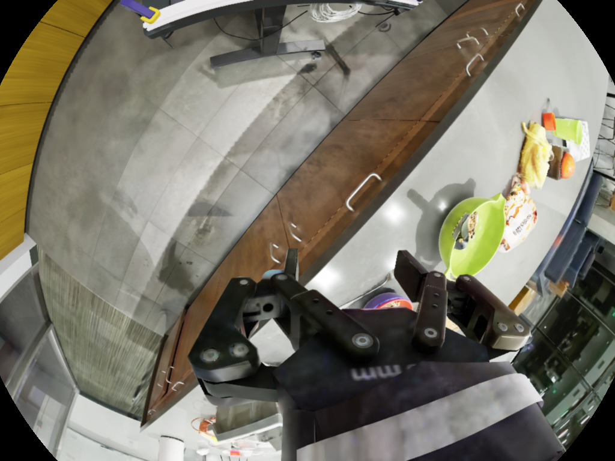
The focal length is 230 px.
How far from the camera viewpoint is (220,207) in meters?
1.282

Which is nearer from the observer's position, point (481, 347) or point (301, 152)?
point (481, 347)

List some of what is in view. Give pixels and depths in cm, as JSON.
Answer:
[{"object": "green bowl", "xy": [478, 249], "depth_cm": 47.8}, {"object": "brown wooden panel", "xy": [434, 41], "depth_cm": 79.2}, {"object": "yellow cloth", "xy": [536, 149], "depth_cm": 38.8}, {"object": "cabinet door", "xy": [337, 155], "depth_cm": 83.9}]

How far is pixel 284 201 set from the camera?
1.016 metres

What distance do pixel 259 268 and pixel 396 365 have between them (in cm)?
75.8

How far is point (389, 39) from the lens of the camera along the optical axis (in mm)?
1012

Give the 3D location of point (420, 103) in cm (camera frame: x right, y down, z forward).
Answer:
(33.5, -37.8, 57.2)

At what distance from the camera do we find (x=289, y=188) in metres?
1.077

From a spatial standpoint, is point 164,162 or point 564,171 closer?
point 564,171

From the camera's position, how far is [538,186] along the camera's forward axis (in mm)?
416

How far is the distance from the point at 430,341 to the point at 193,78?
137.3 cm

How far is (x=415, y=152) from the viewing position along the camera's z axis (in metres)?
0.431

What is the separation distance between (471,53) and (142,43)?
1556 mm

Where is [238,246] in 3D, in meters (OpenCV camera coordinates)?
(-0.371, 0.085, 1.216)

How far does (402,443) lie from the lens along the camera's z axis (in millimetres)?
24

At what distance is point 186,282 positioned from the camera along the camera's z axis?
1.442m

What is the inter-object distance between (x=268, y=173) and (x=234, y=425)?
1173 millimetres

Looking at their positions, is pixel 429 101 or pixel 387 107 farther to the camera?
pixel 387 107
